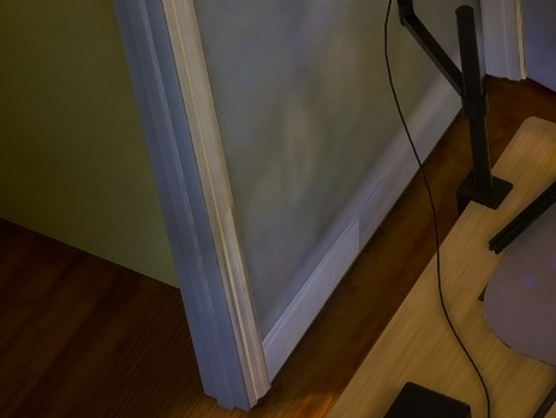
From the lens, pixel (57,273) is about 5.6 metres away.
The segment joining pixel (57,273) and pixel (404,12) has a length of 1.4 metres.
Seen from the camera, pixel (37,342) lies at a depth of 5.5 metres.
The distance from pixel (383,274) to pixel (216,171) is 0.8 metres.
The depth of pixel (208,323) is 5.1 metres.
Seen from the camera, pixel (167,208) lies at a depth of 4.9 metres.
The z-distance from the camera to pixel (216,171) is 4.8 metres.
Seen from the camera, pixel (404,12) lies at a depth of 4.5 metres.
